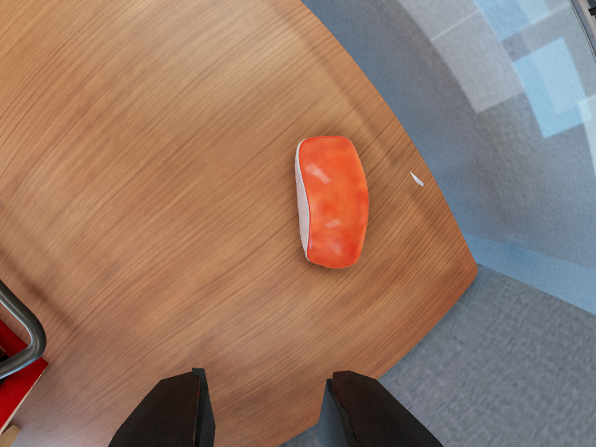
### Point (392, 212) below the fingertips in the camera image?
No.

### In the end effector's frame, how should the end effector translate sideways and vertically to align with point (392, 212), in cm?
You'd move 7.3cm right and 4.0cm up.

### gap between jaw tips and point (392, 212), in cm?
Roughly 12.2cm.

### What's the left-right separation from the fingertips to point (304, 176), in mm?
From here, 17mm right.

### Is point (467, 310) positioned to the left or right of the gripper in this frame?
right

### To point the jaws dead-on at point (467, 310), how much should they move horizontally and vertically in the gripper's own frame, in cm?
Move 14.4cm right and 3.1cm down.

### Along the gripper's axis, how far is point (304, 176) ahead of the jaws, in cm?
5.9cm along the approach axis.

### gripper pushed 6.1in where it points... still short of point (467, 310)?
no

